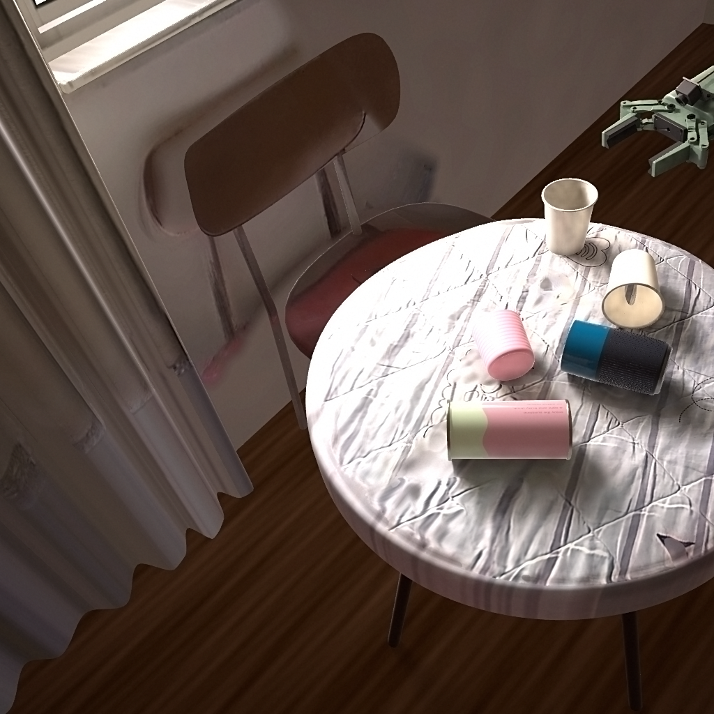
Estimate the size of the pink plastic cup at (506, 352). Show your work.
Actual size ≈ 8.5 cm
Edges: (490, 312), (516, 377)
Apparent size = √((516 - 490)² + (377 - 312)²) = 70 px
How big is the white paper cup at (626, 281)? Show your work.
Actual size ≈ 10.0 cm
Edges: (620, 253), (638, 328)
Apparent size = √((638 - 620)² + (328 - 253)²) = 77 px
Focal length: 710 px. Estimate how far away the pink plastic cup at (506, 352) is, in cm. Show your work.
Depth = focal length × actual size / apparent size = 710 × 8.5 / 70 = 86.2 cm
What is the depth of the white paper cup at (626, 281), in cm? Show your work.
Depth = focal length × actual size / apparent size = 710 × 10.0 / 77 = 92.2 cm
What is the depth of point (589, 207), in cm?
91.7
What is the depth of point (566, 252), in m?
0.979
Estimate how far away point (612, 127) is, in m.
0.960
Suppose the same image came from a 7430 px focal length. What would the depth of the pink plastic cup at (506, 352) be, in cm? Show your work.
Depth = focal length × actual size / apparent size = 7430 × 8.5 / 70 = 902.2 cm
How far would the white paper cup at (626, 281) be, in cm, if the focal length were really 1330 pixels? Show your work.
Depth = focal length × actual size / apparent size = 1330 × 10.0 / 77 = 172.7 cm
